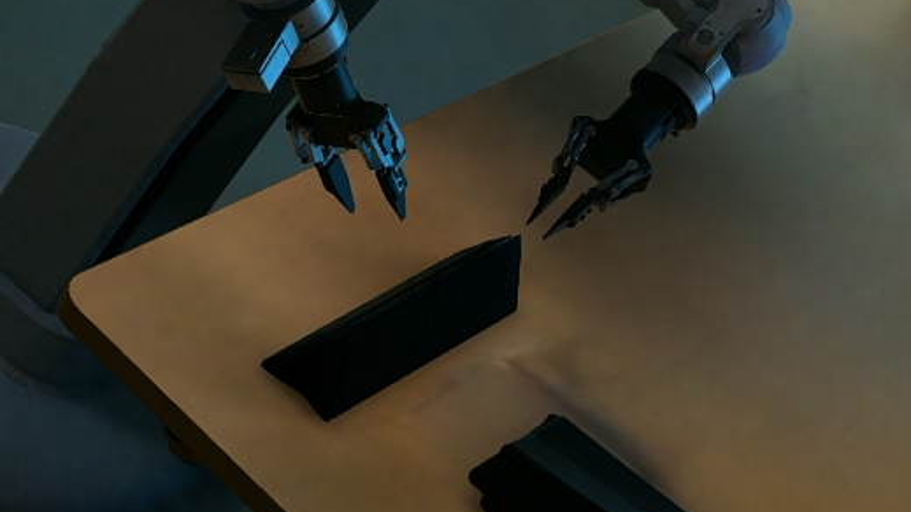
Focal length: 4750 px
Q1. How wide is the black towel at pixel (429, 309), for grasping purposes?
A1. It's about 0.07 metres across.

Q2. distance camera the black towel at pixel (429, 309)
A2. Maybe 4.23 metres.

